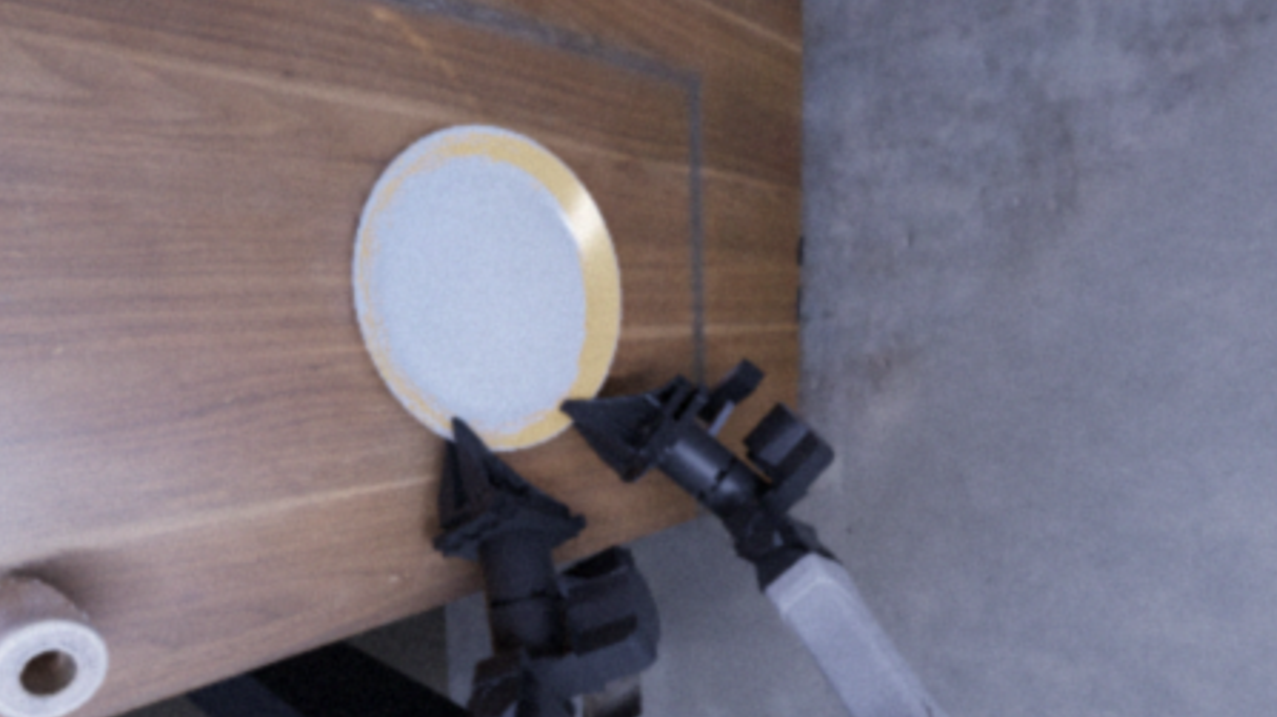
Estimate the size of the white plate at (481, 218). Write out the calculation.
Actual span ≈ 25.6 cm
Edge pixels: (487, 126), (487, 445)
Span in the image = 445 - 126 = 319 px
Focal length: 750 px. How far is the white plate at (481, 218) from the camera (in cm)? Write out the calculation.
Distance = focal length × actual span / span in the image = 750 × 25.6 / 319 = 60.2 cm
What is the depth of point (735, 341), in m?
0.906
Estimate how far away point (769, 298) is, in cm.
95.1
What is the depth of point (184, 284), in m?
0.470
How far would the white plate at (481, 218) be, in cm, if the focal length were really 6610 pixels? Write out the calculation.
Distance = focal length × actual span / span in the image = 6610 × 25.6 / 319 = 530.5 cm
